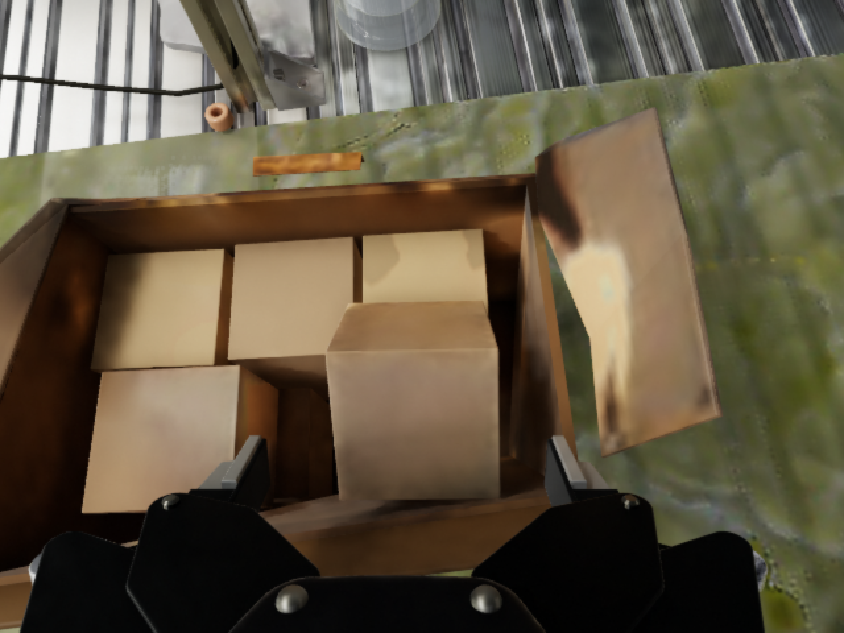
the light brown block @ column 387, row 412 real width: 57 millimetres
